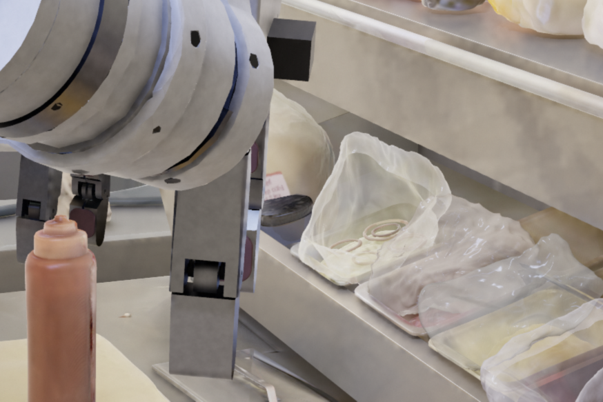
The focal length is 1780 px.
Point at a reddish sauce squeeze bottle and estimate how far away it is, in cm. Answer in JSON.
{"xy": [61, 318], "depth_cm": 174.1}
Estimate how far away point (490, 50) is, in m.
1.52
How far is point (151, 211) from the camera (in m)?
2.80
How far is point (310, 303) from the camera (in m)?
1.94
